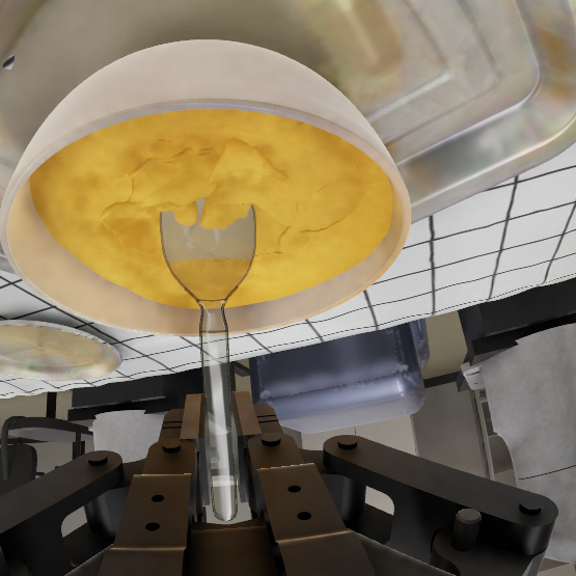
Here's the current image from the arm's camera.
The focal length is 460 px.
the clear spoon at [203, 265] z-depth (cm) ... 14.3
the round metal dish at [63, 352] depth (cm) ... 33.8
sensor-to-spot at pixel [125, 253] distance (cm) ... 14.2
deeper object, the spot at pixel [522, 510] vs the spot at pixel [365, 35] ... spot at pixel [365, 35]
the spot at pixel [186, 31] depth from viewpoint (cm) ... 11.5
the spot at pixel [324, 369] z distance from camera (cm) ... 52.2
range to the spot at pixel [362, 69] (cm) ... 13.5
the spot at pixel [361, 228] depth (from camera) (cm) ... 14.1
